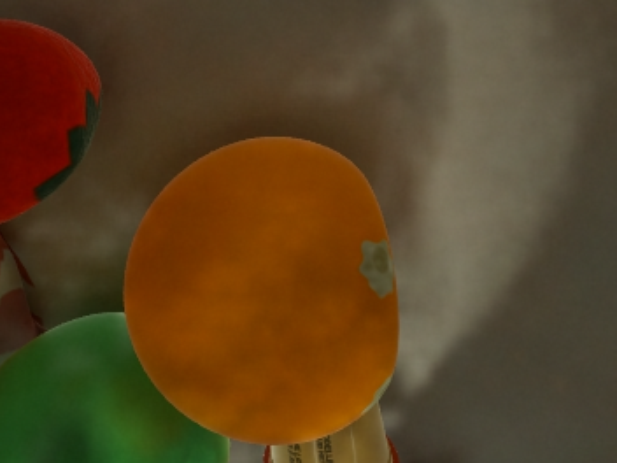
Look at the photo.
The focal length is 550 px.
measured distance point x=163, y=170 to the orange near x=242, y=299: 7.0 cm
measured distance point x=155, y=72 to point x=307, y=427: 9.7 cm
measured distance point x=244, y=160 to point x=556, y=200: 10.4 cm
measured distance point x=609, y=444 to point x=535, y=16: 17.4 cm
nearest pick (point x=163, y=170, the orange near x=242, y=299): The orange near x=242, y=299
lens-to-point x=307, y=427 distance: 12.0 cm
distance from camera to point x=535, y=16: 14.3 cm
foreground pick, point x=556, y=200 vs point x=609, y=444: Point x=556, y=200
